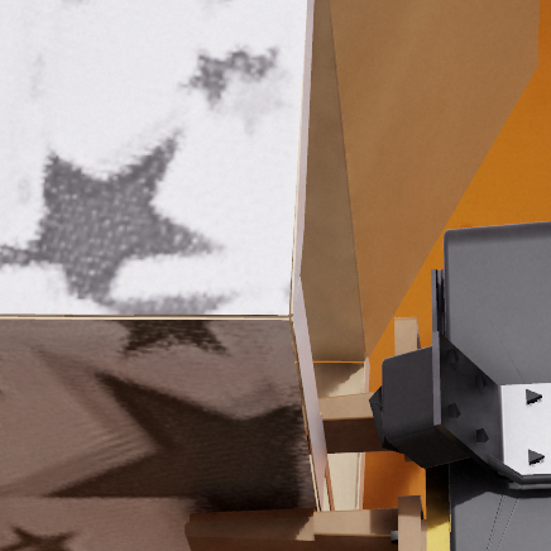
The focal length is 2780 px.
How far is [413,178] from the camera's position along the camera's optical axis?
94.7 centimetres

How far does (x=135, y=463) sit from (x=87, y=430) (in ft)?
0.070

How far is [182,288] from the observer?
67.8cm

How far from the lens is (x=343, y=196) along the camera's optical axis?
88.8 centimetres

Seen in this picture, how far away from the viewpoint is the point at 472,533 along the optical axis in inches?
28.76

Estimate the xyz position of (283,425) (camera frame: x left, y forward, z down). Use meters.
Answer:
(-0.002, 0.719, 0.039)

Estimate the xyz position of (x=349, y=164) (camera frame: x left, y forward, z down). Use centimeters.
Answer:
(-2.3, 87.5, -3.5)

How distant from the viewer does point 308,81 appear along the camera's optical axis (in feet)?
2.379

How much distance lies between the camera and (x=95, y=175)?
69.7 centimetres

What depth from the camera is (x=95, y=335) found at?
26.90 inches

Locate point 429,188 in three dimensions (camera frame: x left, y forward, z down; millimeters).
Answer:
(-53, 968, -30)

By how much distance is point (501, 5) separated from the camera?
37.91 inches

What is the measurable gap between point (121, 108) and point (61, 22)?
0.033m

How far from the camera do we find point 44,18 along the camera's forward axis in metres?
0.724
